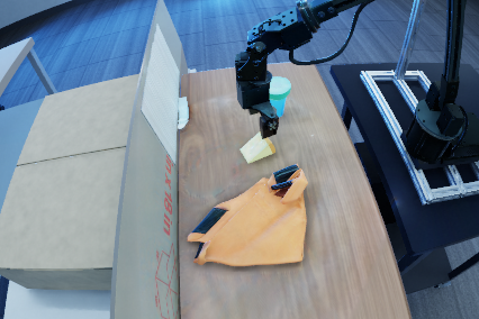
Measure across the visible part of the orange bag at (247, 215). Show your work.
Actual size: about 16.5 cm
Endpoints: (203, 218), (305, 213)
Size in the image = sqrt((305 - 203)^2 + (218 - 213)^2) = 102 px
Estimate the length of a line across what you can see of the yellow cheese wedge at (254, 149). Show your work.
Actual size: about 5.8 cm
Endpoints: (244, 156), (270, 140)
Size in the image = sqrt((270 - 244)^2 + (156 - 140)^2) = 31 px
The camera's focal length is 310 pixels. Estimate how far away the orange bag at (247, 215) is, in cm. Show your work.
Distance = focal length * actual size / size in the image = 310 * 16.5 / 102 = 50.1 cm
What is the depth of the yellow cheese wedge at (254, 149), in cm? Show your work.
Distance = focal length * actual size / size in the image = 310 * 5.8 / 31 = 58.0 cm
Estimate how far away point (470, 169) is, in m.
0.522
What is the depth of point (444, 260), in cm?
96.2
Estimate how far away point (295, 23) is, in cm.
33.6
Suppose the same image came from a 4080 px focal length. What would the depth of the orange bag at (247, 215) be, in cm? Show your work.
Distance = focal length * actual size / size in the image = 4080 * 16.5 / 102 = 660.0 cm
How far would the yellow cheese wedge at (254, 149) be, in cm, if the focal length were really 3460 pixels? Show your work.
Distance = focal length * actual size / size in the image = 3460 * 5.8 / 31 = 647.4 cm
